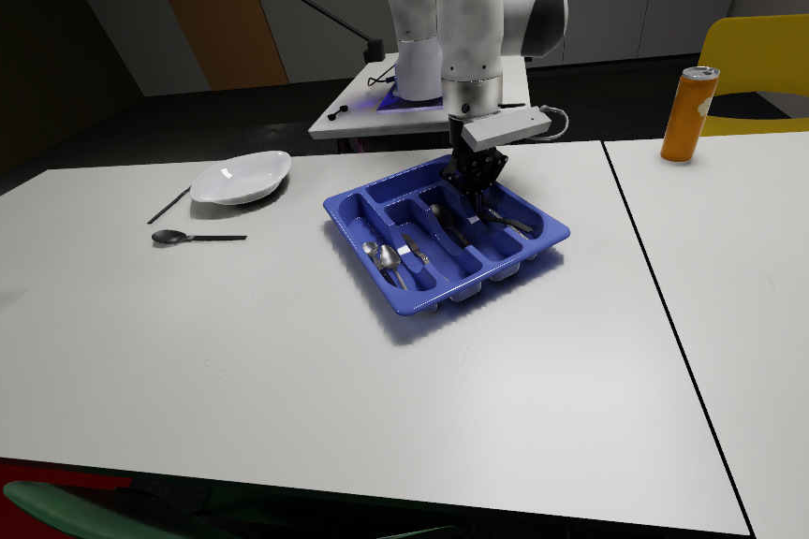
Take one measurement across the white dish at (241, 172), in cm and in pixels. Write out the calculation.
True size ~ 20.9 cm
Edges: (190, 191), (290, 169)
Size in the image = sqrt((290 - 190)**2 + (191 - 169)**2) = 102 px
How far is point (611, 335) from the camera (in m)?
0.47
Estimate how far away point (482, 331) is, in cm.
50.1
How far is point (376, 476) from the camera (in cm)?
38.3
